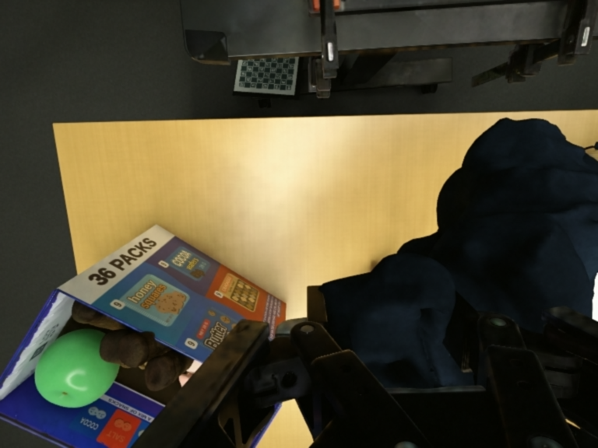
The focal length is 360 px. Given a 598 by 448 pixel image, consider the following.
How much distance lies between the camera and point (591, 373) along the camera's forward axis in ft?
0.362

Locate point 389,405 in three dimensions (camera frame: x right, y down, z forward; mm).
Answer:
(20, 40, 80)

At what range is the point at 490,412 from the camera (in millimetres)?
85

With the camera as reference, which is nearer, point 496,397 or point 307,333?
point 496,397

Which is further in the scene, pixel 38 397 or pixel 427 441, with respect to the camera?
pixel 38 397

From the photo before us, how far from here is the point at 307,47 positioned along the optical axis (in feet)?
1.355

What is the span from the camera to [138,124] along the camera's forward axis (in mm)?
514

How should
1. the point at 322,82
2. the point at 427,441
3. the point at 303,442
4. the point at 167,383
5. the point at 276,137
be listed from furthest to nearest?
the point at 303,442 → the point at 276,137 → the point at 322,82 → the point at 167,383 → the point at 427,441

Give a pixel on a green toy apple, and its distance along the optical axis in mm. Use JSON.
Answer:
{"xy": [78, 377], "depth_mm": 362}

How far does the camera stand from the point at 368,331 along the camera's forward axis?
14.1cm

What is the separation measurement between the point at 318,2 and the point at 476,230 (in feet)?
1.101

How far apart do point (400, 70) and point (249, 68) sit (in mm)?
463

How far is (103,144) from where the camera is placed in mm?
520

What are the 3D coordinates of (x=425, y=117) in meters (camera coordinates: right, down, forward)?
(0.178, -0.151, 0.507)

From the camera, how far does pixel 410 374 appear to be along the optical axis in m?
0.149

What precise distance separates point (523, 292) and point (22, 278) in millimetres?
1687

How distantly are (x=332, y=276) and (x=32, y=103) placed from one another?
1270 millimetres

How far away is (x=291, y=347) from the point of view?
0.121 m
